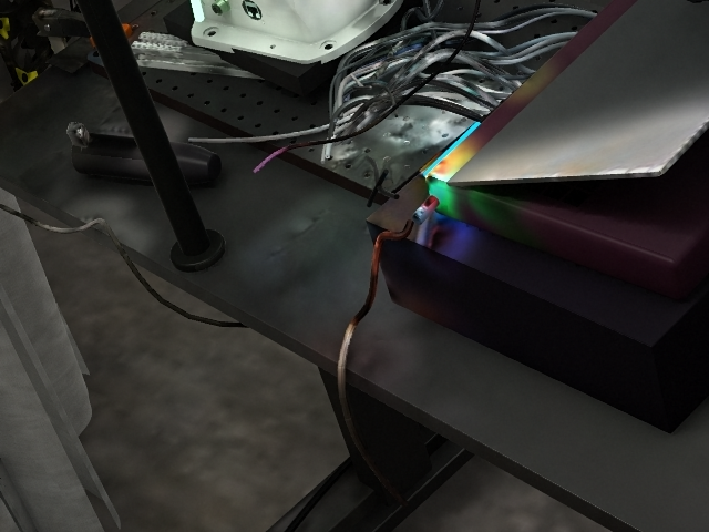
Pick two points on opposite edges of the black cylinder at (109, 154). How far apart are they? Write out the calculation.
True size ≈ 3.9 cm
Endpoints: (107, 176), (111, 135)
Size in pixels = √((111 - 107)² + (176 - 135)²) = 41 px
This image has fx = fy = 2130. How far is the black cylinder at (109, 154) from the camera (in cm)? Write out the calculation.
Depth = focal length × true size / size in pixels = 2130 × 3.9 / 41 = 202.6 cm
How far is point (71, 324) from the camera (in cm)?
315.1
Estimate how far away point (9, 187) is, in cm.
207.6
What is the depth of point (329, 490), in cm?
261.6
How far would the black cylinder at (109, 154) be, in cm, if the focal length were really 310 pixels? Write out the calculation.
Depth = focal length × true size / size in pixels = 310 × 3.9 / 41 = 29.5 cm
